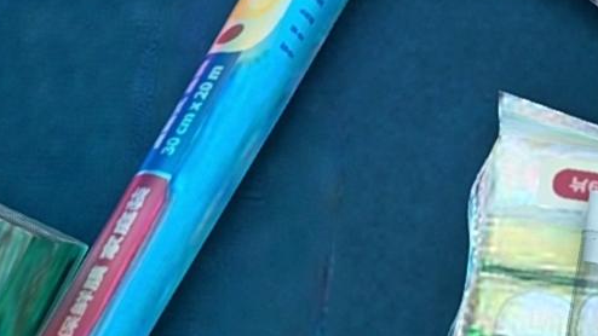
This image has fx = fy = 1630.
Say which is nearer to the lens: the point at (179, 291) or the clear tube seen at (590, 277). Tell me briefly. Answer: Looks like the clear tube seen at (590, 277).
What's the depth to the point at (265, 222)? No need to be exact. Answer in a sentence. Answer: I'd say 31 inches.
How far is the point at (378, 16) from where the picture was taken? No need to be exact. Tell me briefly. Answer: Roughly 32 inches.
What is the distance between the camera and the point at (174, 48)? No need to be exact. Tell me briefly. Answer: 32 inches.
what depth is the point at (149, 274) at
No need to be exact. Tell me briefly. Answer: 30 inches from the camera.
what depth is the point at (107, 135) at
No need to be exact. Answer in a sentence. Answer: That's 32 inches.
